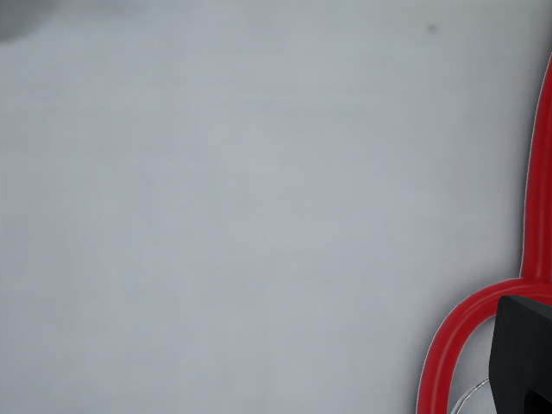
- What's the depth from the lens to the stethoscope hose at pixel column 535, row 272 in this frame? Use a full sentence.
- From the lens, the stethoscope hose at pixel column 535, row 272 is about 21.3 centimeters away.
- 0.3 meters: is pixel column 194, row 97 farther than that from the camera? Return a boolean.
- False
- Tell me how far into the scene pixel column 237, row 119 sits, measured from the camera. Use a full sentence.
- In camera coordinates, pixel column 237, row 119 has a depth of 23.5 centimeters.
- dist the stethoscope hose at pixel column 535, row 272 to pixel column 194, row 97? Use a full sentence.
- The actual distance between the stethoscope hose at pixel column 535, row 272 and pixel column 194, row 97 is close to 11.3 centimeters.
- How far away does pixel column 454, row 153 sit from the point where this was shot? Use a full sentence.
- From where the picture was taken, pixel column 454, row 153 is about 23.2 centimeters away.
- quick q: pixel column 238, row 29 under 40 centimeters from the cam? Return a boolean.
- True
